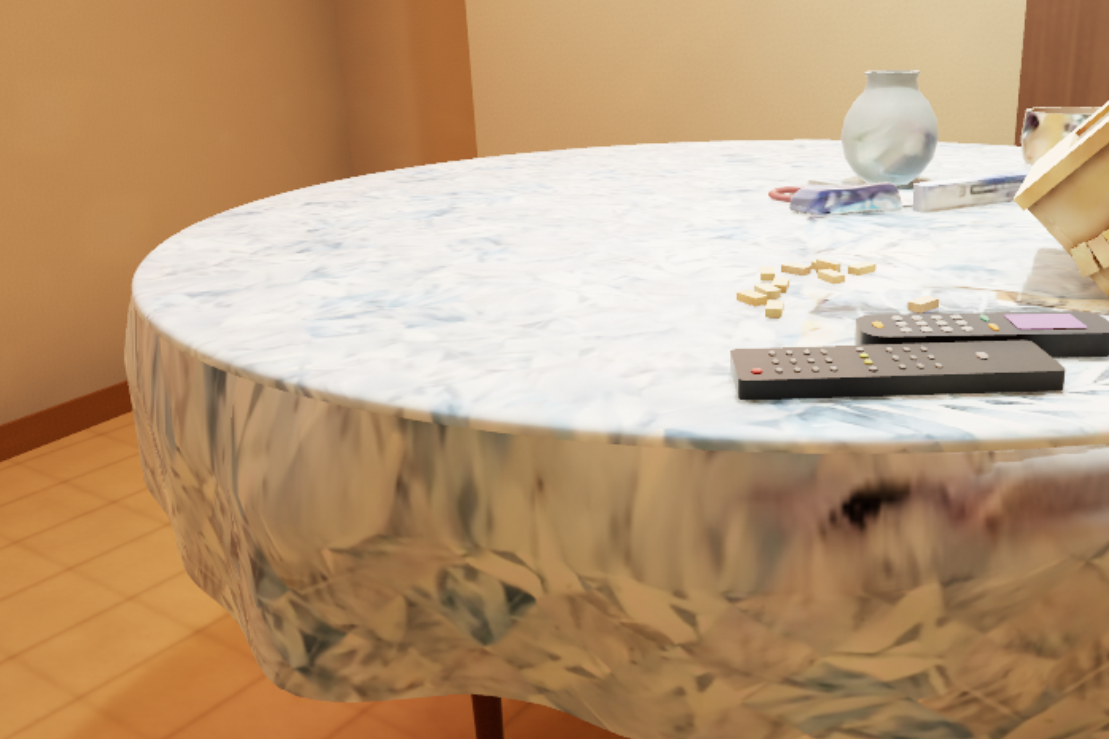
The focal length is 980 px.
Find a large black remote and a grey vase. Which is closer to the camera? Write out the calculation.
Large black remote: pixel (820, 379), depth ≈ 47.2 cm
Grey vase: pixel (891, 129), depth ≈ 103.3 cm
Compare the depths: 47.2 < 103.3
Answer: large black remote
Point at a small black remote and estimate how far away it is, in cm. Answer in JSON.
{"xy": [904, 328], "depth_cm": 53.0}
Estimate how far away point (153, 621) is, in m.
1.606
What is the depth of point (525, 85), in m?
2.198
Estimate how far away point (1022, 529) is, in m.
0.426
